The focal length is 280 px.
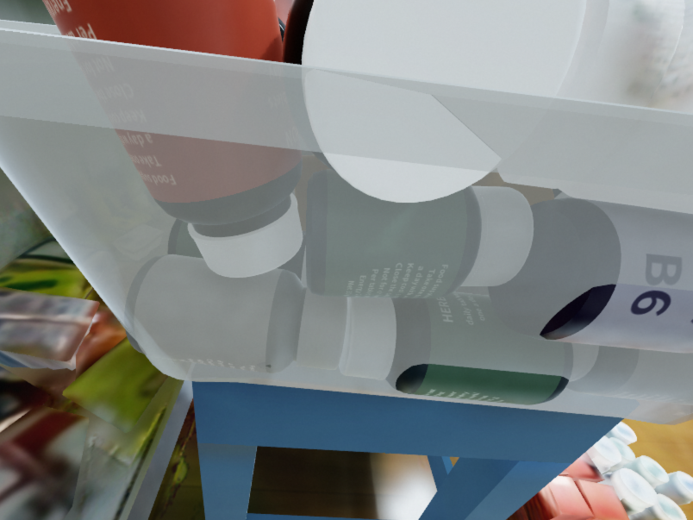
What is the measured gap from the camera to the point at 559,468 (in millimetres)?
211

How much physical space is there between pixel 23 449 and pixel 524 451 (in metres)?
0.475

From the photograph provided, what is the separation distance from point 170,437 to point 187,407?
0.073 metres

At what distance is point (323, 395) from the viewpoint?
147 millimetres

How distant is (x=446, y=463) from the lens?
0.354m

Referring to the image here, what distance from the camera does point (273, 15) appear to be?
0.273 feet

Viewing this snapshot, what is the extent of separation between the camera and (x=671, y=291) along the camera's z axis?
0.091m

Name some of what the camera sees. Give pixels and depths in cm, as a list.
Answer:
- yellow green snack pack [134,375]: 31.1 cm
- bottle [678,317]: 9.4 cm
- plastic bin [184,148]: 5.7 cm

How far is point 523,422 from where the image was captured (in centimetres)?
17.5

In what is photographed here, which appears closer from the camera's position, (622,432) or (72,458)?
(72,458)

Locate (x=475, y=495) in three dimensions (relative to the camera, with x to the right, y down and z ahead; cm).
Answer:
(11.1, 21.6, 24.6)

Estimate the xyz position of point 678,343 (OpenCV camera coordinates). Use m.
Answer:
(0.104, 0.029, 0.102)

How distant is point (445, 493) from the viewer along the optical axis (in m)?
0.297

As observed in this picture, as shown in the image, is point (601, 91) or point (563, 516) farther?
point (563, 516)

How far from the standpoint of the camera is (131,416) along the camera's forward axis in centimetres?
27.6

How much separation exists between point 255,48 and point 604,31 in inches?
3.24

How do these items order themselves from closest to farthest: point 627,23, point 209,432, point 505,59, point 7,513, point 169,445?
point 505,59, point 627,23, point 209,432, point 7,513, point 169,445

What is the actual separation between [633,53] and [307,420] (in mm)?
188
